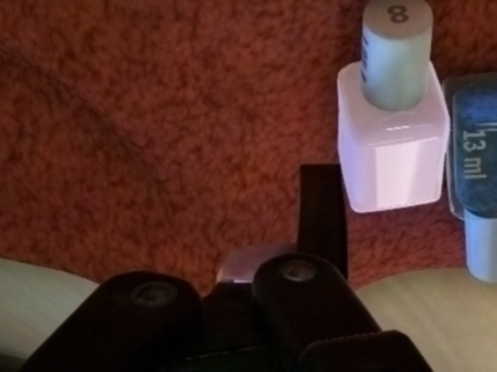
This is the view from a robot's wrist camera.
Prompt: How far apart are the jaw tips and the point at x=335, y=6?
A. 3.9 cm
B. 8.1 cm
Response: B. 8.1 cm

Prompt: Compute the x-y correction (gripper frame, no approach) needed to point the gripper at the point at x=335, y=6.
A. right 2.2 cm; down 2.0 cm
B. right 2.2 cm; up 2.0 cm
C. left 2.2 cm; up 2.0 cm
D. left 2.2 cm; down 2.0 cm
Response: C. left 2.2 cm; up 2.0 cm

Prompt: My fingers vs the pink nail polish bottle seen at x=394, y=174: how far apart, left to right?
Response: left 0.4 cm

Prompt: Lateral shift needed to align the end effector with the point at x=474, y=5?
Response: right 1.6 cm

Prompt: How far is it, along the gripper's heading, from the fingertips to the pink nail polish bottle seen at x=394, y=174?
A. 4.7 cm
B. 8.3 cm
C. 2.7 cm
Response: B. 8.3 cm

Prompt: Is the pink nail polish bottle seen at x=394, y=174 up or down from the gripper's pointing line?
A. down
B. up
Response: A. down

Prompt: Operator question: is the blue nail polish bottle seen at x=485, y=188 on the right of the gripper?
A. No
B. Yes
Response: B. Yes

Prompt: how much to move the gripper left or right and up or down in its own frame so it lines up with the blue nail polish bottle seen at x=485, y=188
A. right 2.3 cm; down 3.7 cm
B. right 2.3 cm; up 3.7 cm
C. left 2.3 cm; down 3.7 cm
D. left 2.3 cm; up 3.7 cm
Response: A. right 2.3 cm; down 3.7 cm

